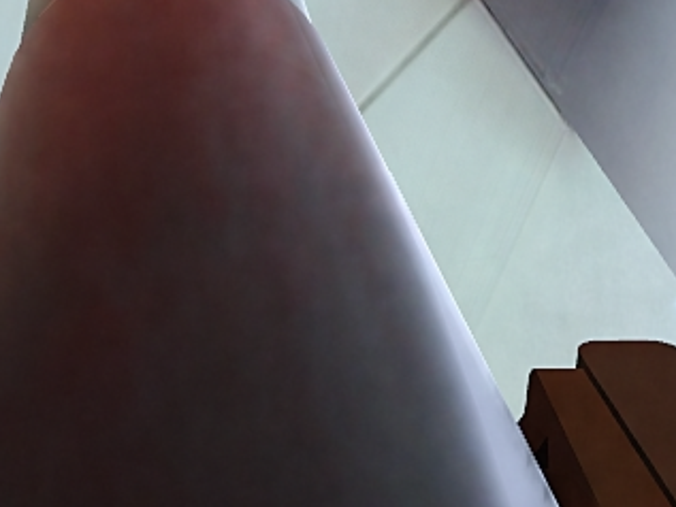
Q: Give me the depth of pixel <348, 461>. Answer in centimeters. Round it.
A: 5
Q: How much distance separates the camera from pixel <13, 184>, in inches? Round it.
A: 3
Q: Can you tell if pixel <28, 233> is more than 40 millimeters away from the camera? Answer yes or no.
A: Yes
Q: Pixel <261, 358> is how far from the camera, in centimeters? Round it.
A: 5
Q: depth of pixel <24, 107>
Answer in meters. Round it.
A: 0.08
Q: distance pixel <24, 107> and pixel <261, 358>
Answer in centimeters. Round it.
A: 4
